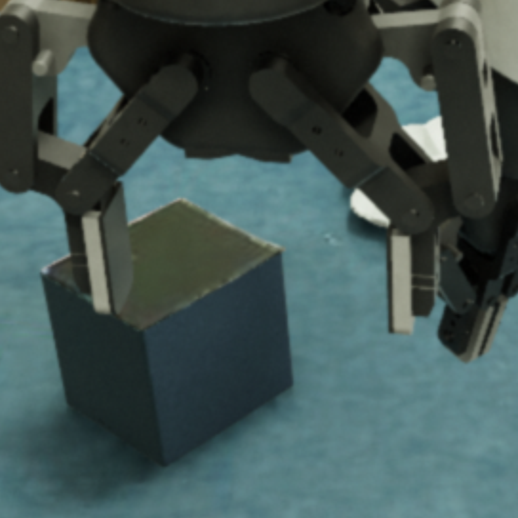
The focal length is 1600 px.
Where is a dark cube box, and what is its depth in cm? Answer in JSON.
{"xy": [176, 336], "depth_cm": 87.0}
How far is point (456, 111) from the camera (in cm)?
43.7
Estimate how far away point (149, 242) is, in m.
0.923
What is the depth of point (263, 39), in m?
0.438
